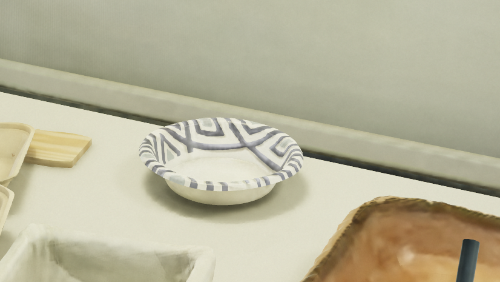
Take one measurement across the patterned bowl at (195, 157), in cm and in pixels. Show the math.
Physical span ~ 14.7 cm
Edge pixels: (142, 161), (303, 161)
Span in the image = 303 - 142 = 161 px
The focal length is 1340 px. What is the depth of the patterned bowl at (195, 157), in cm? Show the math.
Depth = focal length * physical span / span in the image = 1340 * 14.7 / 161 = 122.3 cm
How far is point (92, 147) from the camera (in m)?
1.321
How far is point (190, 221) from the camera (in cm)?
118.7
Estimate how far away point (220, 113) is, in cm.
143.5
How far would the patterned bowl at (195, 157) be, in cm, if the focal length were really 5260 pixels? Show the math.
Depth = focal length * physical span / span in the image = 5260 * 14.7 / 161 = 480.3 cm
